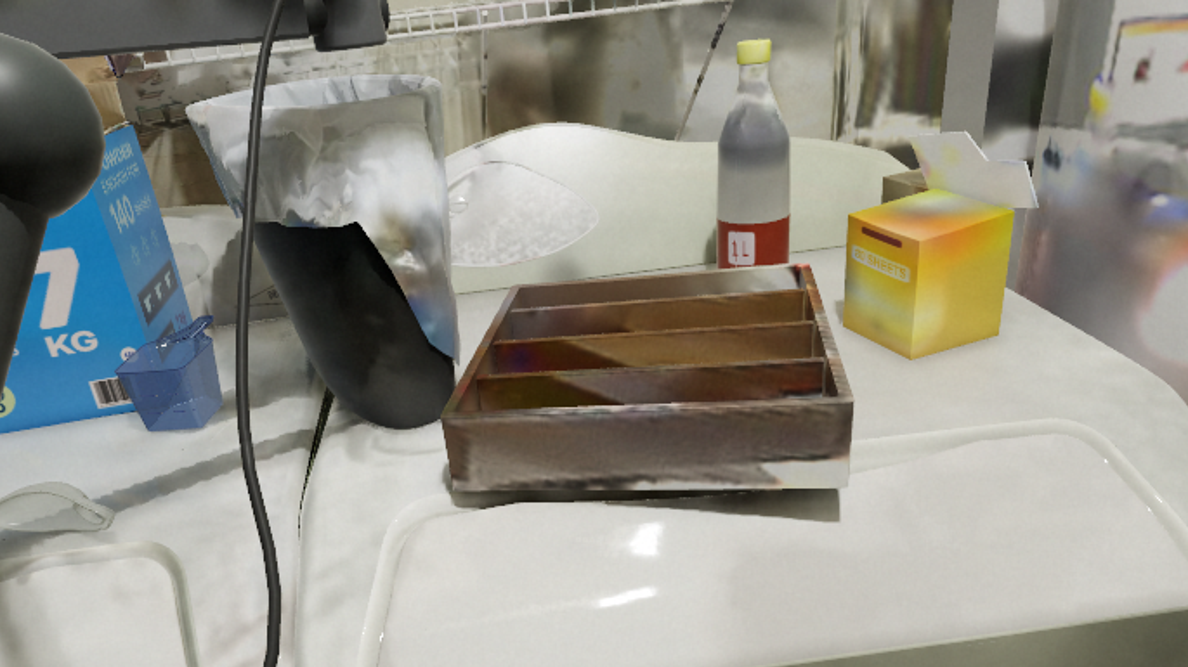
The blue scoop located at [191, 388] is approximately 7.8 centimeters in width.
